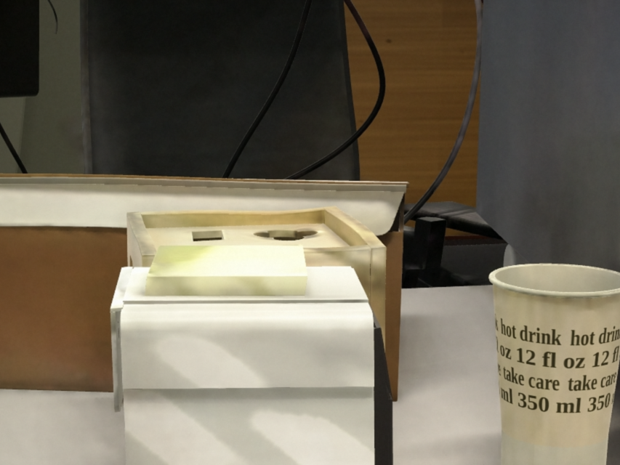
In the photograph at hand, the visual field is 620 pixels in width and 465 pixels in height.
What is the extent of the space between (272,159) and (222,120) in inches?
3.99

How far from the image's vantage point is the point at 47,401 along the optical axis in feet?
3.129

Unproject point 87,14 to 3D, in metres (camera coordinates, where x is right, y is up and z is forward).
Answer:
(-0.348, 0.341, 2.132)

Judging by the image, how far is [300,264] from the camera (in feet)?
2.234

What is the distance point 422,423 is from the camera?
91.3 centimetres

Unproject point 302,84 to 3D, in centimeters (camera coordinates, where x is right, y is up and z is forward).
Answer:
(-1.2, 24.0, 221.0)

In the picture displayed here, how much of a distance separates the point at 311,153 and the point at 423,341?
3.539 feet

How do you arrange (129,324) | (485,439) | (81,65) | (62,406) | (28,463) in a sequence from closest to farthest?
(129,324), (28,463), (485,439), (62,406), (81,65)

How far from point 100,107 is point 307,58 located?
34.7 centimetres

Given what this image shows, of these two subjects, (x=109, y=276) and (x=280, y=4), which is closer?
(x=109, y=276)

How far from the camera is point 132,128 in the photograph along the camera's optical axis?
2.147 metres

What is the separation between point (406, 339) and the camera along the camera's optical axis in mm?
1133

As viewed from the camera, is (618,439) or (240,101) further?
(240,101)

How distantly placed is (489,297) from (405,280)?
0.816 m

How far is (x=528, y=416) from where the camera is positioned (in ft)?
2.580

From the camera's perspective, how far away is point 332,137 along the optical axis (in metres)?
2.183

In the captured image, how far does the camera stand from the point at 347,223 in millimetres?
843
